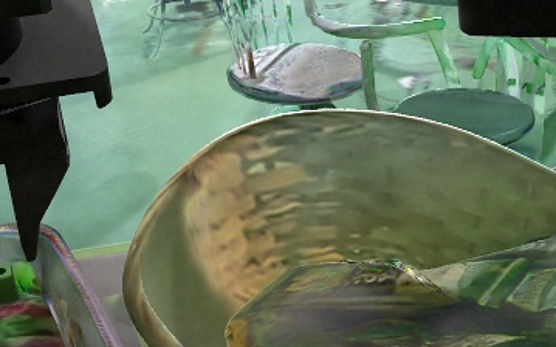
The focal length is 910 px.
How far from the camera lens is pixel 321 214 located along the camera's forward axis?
0.433 metres

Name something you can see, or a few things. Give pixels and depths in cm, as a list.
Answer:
- basket [330, 195]: 43.1 cm

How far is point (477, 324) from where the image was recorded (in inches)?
12.23

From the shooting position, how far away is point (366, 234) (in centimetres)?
43.2

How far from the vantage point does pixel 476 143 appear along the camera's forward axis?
399 millimetres

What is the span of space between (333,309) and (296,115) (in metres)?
0.117

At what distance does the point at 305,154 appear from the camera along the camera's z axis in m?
0.425

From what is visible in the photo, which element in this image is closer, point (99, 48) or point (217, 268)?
point (99, 48)

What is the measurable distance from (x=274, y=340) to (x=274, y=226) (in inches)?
4.95

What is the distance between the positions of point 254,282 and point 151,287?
0.269ft

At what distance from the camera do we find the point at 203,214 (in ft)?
1.341

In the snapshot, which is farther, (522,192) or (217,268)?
(217,268)

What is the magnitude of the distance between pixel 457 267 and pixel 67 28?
0.169m

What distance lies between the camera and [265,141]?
16.50 inches

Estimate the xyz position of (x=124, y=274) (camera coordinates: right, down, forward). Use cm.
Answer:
(-5.6, 3.7, 33.6)

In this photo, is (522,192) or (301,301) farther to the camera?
(522,192)

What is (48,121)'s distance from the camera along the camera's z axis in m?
0.292

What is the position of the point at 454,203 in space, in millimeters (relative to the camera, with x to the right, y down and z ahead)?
(81, 14, 414)
